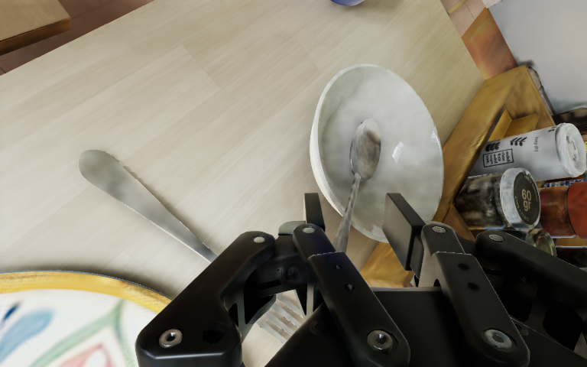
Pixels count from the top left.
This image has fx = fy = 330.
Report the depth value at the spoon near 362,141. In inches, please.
11.9

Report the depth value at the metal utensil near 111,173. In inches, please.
8.0

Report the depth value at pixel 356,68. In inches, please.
10.2

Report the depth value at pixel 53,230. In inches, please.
7.3

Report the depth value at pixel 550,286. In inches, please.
4.0

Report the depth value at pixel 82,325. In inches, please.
6.9

